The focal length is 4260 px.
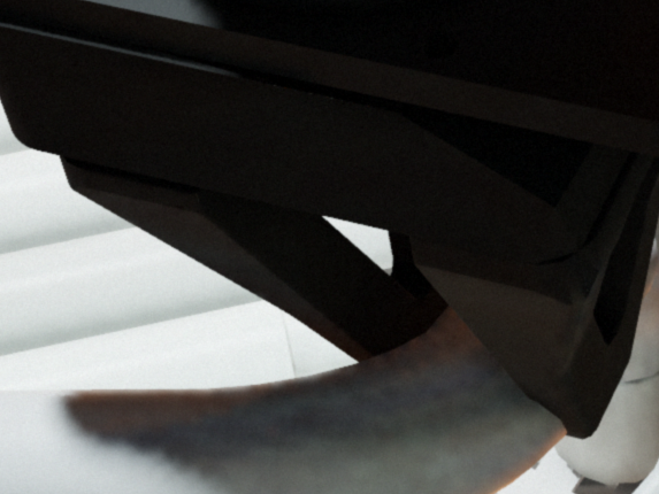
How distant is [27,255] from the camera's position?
0.704 m

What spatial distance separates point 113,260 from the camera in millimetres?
701

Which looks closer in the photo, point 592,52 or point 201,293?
point 592,52

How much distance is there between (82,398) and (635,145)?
0.104 metres

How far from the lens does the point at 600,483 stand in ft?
2.302

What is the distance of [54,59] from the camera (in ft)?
1.526

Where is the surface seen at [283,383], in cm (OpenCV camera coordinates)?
(-0.6, 1.6, 51.2)

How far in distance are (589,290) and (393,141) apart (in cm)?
2.7

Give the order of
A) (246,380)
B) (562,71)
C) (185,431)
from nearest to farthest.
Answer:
(562,71) → (185,431) → (246,380)

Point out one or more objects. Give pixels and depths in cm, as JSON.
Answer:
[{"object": "white handle", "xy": [147, 483], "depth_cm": 50.6}]

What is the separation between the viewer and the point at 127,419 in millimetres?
509

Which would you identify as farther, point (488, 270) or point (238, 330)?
point (238, 330)

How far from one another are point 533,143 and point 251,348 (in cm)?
24.4

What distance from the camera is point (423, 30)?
443 mm

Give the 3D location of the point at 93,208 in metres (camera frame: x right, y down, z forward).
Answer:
(-0.039, -0.006, 0.708)

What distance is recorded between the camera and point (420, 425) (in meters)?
0.507

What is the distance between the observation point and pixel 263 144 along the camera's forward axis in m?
0.465

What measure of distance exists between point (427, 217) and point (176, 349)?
0.237 m
